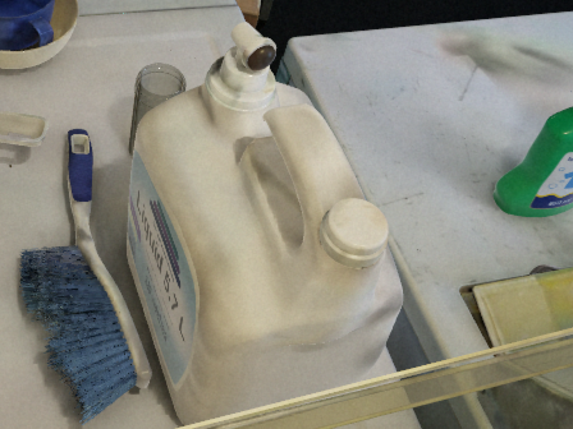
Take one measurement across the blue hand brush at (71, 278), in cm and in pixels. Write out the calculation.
True size ≈ 7.3 cm
Opposite edges: (21, 292), (106, 269)
Apparent size = sqrt((106 - 21)^2 + (292 - 269)^2) = 88 px
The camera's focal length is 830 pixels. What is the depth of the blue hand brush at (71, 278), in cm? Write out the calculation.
Distance from the camera = focal length * true size / apparent size = 830 * 7.3 / 88 = 68.9 cm
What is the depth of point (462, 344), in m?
0.831
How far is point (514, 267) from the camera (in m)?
0.903
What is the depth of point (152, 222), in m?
0.634
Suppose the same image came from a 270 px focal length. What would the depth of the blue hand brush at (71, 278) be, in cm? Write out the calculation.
Distance from the camera = focal length * true size / apparent size = 270 * 7.3 / 88 = 22.4 cm
